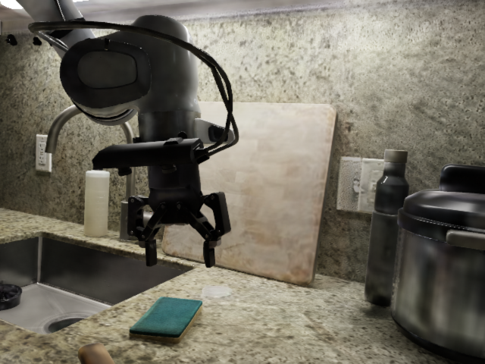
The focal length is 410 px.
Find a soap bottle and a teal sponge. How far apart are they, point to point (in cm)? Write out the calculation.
Soap bottle: at (95, 214), depth: about 109.3 cm
Teal sponge: at (176, 324), depth: about 58.7 cm
Difference across the image: about 32.3 cm
Depth difference = 109.3 - 58.7 = 50.6 cm
Total distance = sqrt(difference across the image^2 + depth difference^2) = sqrt(32.3^2 + 50.6^2) = 60.0 cm
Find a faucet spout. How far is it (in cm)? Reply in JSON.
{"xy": [51, 144], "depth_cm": 97.7}
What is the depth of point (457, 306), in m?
0.551
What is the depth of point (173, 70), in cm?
53.0
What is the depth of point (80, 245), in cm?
106.8
